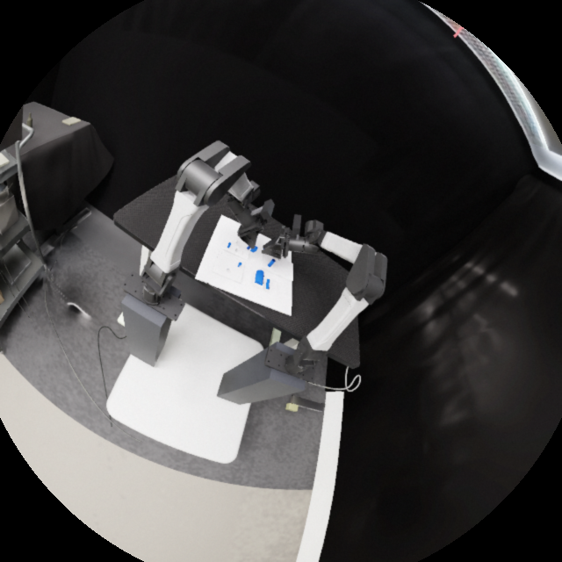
By my estimate, the cart located at (39, 266) is 29.7 in from the camera.
Seen from the camera, the spot at (103, 288) lies at a depth of 46.9 in.
The direct distance between the cart located at (39, 266) and the spot at (79, 352) works out to 25.2 in.
Measured from the camera, the spot at (331, 273) is 46.4 in away.
The spot at (238, 479) lies at a distance from the spot at (331, 273) of about 58.4 in.
The spot at (222, 430) is at a depth of 35.4 in.
In camera coordinates, the spot at (238, 479) has a depth of 38.6 in.
In this image, the depth of the spot at (112, 297) is roughly 47.7 in.
